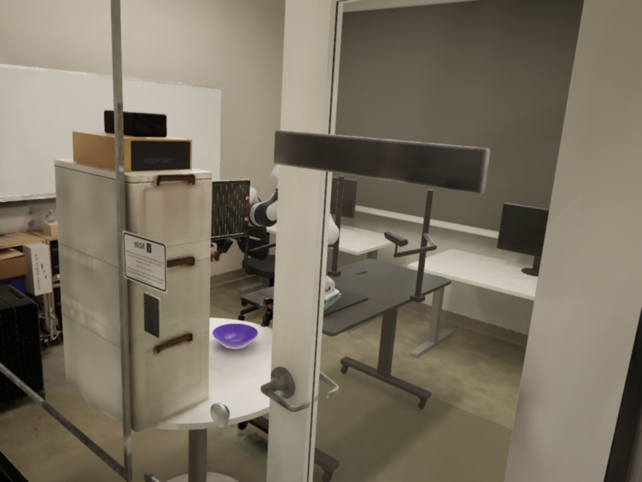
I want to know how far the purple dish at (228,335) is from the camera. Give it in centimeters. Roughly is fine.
237 centimeters
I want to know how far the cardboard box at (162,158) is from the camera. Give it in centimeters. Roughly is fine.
163 centimeters
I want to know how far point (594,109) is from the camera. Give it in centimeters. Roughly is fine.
82 centimeters
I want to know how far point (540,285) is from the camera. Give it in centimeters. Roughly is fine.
92 centimeters
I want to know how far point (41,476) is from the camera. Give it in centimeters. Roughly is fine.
248 centimeters
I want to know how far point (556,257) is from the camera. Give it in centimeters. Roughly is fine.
89 centimeters
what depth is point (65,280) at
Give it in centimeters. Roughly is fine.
180 centimeters
